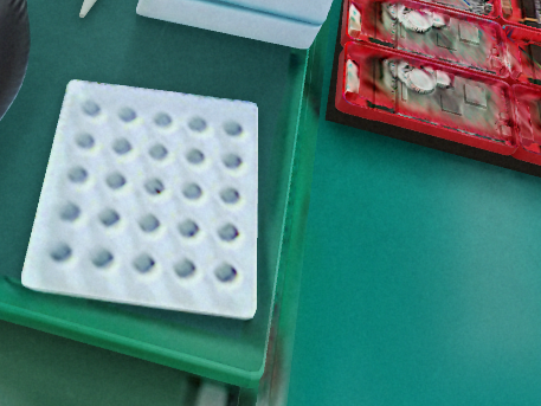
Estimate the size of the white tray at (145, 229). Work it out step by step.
True span ≈ 13.1 cm
Edge pixels: (43, 183), (256, 212)
Span in pixels = √((256 − 43)² + (212 − 183)²) = 215 px
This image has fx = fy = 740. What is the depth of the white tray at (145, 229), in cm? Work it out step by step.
Distance from the camera = focal length × true span / span in pixels = 740 × 13.1 / 215 = 45.1 cm
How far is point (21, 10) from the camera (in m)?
0.403
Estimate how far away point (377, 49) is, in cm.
56.1
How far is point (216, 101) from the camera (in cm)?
51.0
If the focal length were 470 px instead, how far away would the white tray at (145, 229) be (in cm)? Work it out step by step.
Distance from the camera = focal length × true span / span in pixels = 470 × 13.1 / 215 = 28.6 cm
